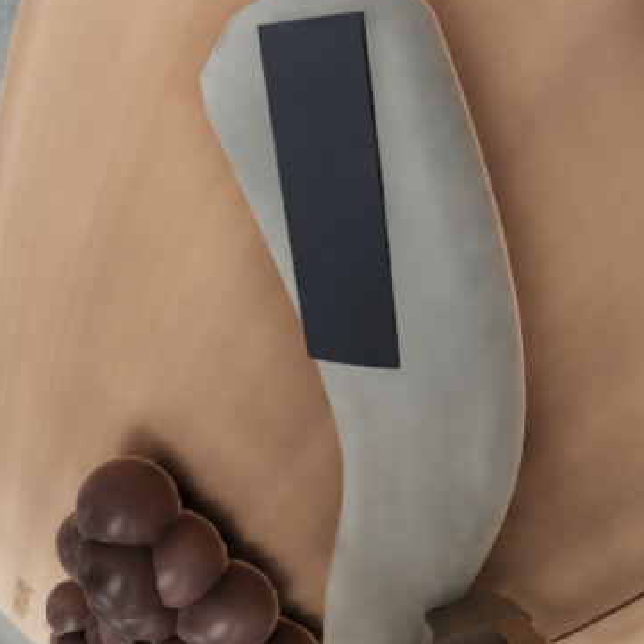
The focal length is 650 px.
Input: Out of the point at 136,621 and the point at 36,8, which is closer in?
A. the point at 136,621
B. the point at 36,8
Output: B
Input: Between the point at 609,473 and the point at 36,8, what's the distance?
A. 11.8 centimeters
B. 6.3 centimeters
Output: A
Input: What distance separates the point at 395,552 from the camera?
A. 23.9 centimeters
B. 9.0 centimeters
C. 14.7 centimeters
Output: B
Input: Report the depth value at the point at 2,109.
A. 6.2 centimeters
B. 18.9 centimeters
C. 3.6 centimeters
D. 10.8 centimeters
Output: D
